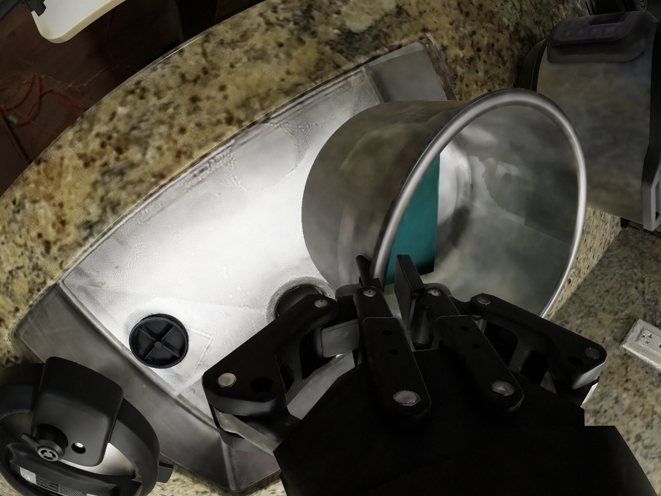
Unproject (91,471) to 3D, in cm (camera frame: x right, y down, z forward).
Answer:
(-24.8, 23.2, 23.0)

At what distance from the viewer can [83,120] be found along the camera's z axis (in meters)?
0.20

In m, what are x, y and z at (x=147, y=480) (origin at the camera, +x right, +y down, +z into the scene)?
(-0.201, 0.256, 0.268)

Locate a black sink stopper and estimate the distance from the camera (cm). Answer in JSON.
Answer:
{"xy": [167, 346], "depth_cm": 41.6}

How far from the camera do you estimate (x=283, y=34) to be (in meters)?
0.23

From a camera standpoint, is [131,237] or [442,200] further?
[131,237]

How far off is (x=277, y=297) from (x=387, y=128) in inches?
13.78

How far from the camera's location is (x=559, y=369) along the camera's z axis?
85 millimetres

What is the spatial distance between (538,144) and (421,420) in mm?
222

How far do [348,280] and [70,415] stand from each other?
0.27 m

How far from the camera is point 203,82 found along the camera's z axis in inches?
8.78

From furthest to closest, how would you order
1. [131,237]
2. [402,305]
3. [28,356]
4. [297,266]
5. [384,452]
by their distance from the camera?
[297,266] → [131,237] → [28,356] → [402,305] → [384,452]

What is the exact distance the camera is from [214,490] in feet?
1.20

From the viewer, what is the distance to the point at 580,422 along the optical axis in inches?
2.43

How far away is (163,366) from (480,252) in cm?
43.1

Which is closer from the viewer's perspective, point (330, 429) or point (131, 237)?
point (330, 429)

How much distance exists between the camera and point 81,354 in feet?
1.05

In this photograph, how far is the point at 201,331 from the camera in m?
0.45
